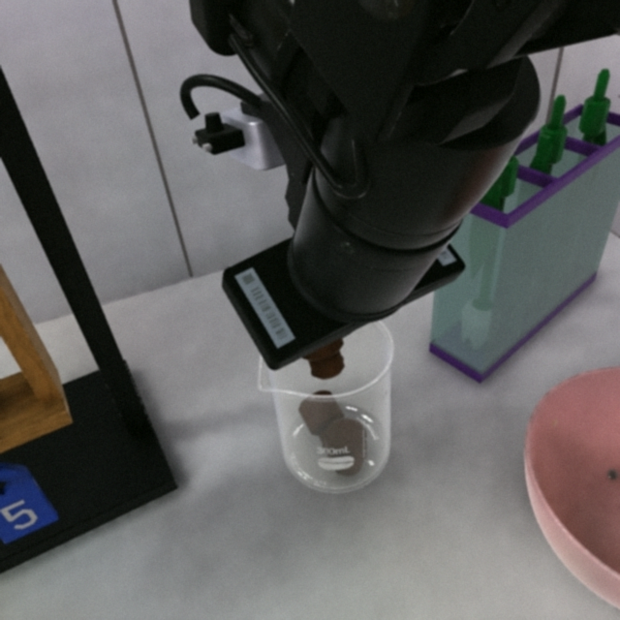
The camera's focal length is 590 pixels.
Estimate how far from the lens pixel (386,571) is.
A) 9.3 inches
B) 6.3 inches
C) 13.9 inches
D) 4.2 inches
C
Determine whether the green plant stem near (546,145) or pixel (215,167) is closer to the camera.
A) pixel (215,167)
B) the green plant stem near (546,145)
B
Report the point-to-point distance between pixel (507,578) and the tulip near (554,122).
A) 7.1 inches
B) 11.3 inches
B
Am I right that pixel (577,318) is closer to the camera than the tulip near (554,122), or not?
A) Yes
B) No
B
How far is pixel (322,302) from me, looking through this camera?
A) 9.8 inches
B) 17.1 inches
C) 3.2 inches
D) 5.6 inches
A
